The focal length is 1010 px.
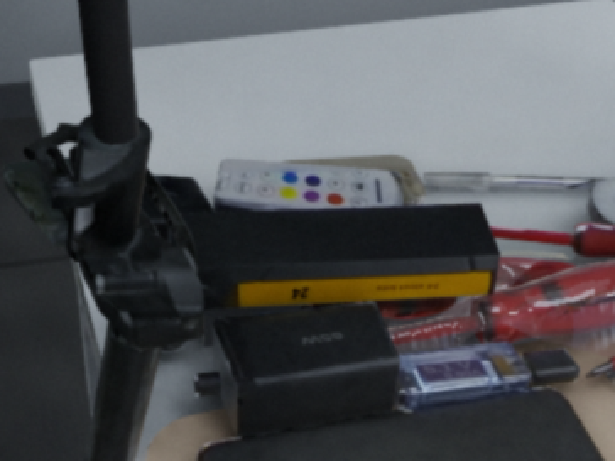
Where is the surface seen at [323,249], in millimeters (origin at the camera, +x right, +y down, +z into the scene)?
(7, 8, 446)

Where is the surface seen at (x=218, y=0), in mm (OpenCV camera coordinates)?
(-168, -436, 1902)

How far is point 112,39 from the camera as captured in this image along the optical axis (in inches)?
10.97

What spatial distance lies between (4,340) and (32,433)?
184 millimetres

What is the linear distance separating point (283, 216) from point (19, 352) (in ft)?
3.582

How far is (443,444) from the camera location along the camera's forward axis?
41.9 cm

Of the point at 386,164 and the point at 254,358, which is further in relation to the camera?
the point at 386,164

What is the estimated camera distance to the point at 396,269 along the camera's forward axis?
1.473ft

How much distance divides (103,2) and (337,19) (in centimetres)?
176.9

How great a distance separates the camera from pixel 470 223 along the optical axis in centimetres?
46.8

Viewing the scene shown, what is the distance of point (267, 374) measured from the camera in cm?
40.6

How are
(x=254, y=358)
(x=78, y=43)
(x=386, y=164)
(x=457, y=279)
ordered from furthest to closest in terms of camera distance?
(x=78, y=43)
(x=386, y=164)
(x=457, y=279)
(x=254, y=358)

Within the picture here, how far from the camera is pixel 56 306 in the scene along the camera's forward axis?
5.042 feet

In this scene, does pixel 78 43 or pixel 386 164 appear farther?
pixel 78 43

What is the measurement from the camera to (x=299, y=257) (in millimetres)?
440

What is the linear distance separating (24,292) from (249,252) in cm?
119.0

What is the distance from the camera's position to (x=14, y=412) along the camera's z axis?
1.375m
